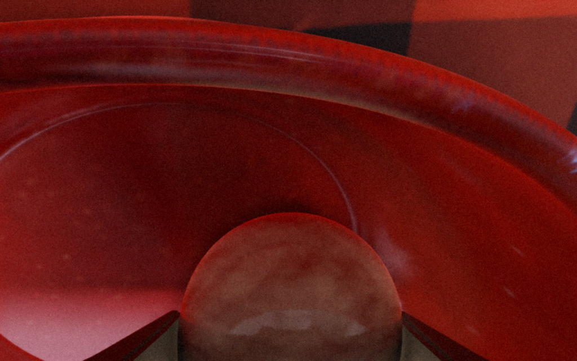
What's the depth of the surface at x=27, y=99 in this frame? About 9.7 cm
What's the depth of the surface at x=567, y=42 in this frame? About 11.6 cm
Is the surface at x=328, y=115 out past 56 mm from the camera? Yes
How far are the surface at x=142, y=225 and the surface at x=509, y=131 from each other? About 8.8 cm
